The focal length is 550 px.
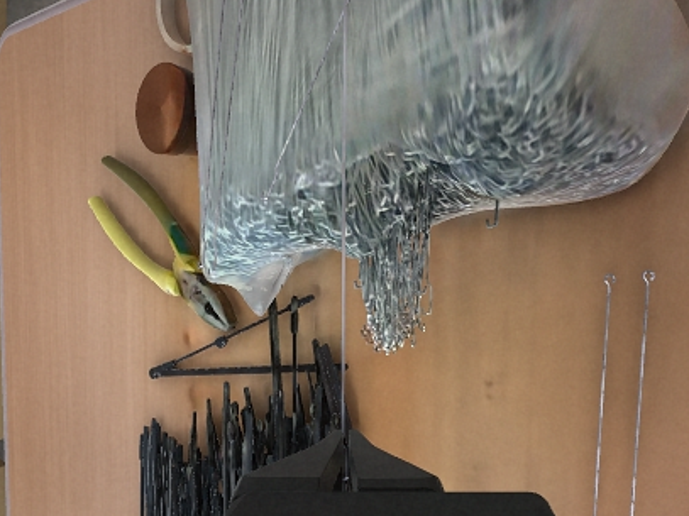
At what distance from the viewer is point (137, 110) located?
373 mm

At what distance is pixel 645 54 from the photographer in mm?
181

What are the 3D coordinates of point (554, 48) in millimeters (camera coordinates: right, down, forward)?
(69, -69, 177)

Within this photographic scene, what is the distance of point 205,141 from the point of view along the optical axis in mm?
274

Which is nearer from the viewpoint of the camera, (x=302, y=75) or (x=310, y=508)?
(x=310, y=508)

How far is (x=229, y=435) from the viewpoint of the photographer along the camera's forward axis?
33.4 cm

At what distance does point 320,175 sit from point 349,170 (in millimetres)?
13

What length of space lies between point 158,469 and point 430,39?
38.0cm

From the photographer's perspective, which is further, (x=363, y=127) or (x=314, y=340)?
(x=314, y=340)

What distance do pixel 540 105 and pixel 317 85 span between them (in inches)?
3.76

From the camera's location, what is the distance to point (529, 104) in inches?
6.82

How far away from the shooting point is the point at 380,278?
224 millimetres

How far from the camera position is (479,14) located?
0.185 metres

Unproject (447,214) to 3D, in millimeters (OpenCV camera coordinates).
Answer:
(44, -19, 229)

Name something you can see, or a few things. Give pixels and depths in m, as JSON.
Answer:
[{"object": "white ring", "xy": [161, 0], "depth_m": 0.395}, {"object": "long thin black rod", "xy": [275, 305], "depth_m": 0.337}, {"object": "pliers", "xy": [181, 281], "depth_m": 0.395}]

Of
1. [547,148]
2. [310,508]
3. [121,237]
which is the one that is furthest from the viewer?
[121,237]

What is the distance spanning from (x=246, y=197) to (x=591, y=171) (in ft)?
0.457

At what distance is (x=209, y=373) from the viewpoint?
1.280 feet
